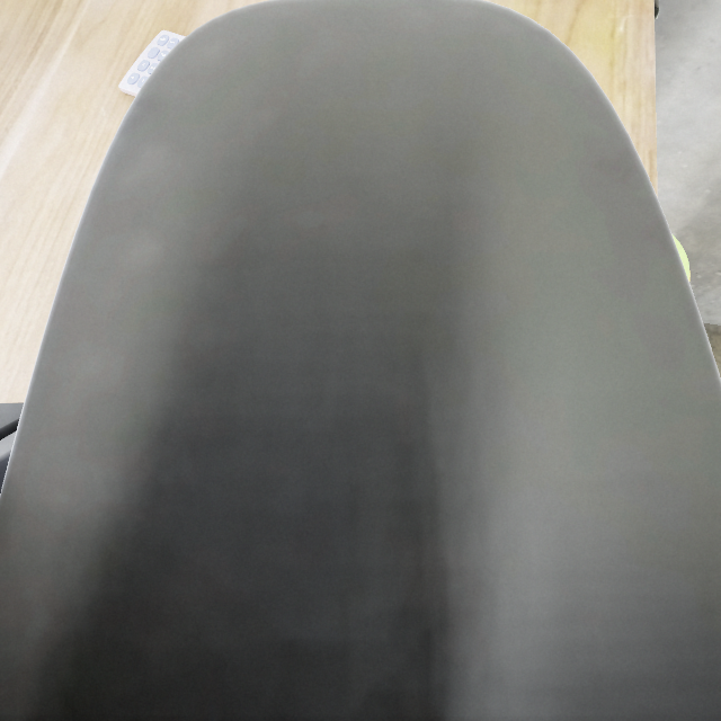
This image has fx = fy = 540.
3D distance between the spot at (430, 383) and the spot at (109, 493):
3 cm
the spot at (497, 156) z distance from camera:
6 cm
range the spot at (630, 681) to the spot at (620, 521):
1 cm
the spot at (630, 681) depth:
4 cm
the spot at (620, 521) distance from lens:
4 cm
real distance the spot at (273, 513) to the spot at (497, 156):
4 cm
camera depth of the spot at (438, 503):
4 cm
